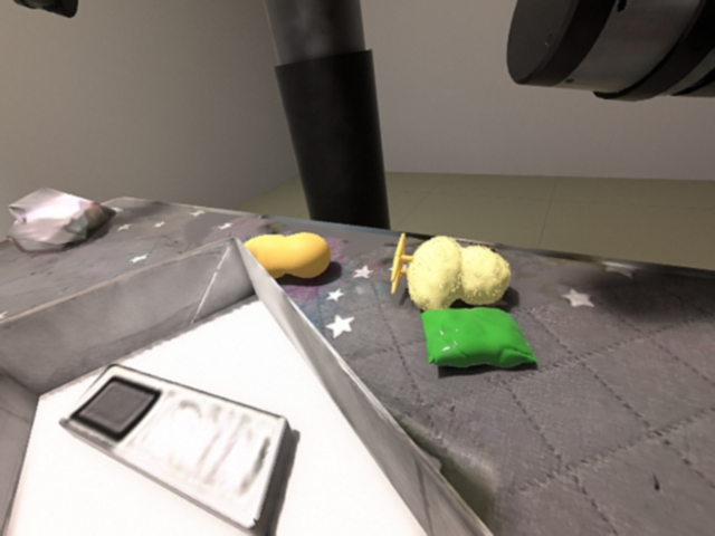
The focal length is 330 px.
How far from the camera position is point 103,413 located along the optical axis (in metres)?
0.209

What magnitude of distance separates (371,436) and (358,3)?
0.537 meters

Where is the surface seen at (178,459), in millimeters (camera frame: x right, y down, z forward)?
(-97, 103, 175)

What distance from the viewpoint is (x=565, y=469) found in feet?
0.527

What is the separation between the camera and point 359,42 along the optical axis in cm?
46.8

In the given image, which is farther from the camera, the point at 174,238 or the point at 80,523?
the point at 174,238

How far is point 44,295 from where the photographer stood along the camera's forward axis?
39.6 cm

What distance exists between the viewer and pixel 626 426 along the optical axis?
17.3 cm

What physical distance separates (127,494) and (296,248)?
0.676ft

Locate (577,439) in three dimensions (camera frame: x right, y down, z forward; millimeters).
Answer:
(116, 90, 171)

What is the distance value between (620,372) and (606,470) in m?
0.068

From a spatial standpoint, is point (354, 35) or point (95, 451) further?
point (354, 35)

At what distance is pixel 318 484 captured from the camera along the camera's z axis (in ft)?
0.553

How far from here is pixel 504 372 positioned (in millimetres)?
212

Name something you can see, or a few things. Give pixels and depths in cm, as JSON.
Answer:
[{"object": "green packet", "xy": [470, 333], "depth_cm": 21.1}, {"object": "crumpled plastic bag", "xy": [65, 216], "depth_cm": 50.6}, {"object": "yellow plush chick", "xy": [448, 280], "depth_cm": 24.4}]

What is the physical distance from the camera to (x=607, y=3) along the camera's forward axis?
0.134 m

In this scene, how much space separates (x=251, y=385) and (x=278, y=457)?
2.67 inches

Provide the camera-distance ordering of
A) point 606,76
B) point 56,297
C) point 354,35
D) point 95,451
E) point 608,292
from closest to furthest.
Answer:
point 606,76 < point 95,451 < point 608,292 < point 56,297 < point 354,35
